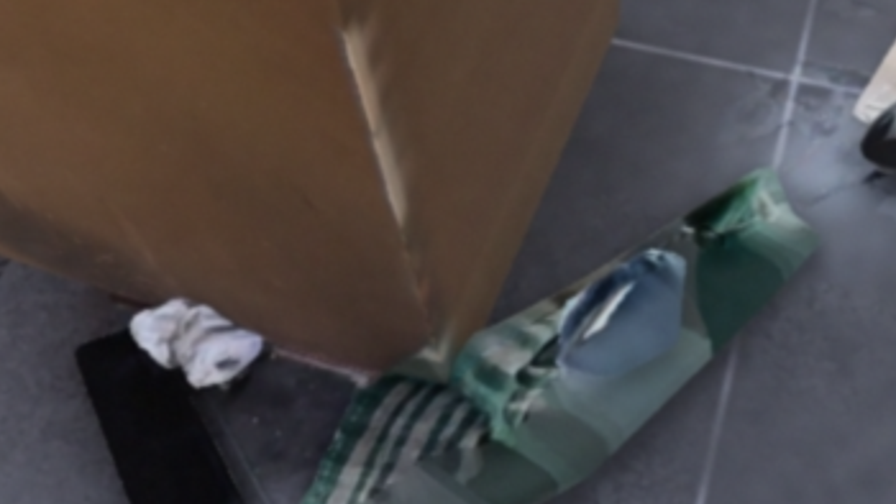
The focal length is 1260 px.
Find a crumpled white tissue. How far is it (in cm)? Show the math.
Location: (213, 351)
Endpoints: (141, 313), (240, 368)
Apparent span = sqrt((240 - 141)^2 + (368 - 313)^2) = 113 px
Physical span ≈ 5.6 cm
Depth = focal length * physical span / apparent span = 1260 * 5.6 / 113 = 62.4 cm
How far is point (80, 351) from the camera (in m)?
0.637
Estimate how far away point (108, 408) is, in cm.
62.0
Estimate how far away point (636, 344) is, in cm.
59.2
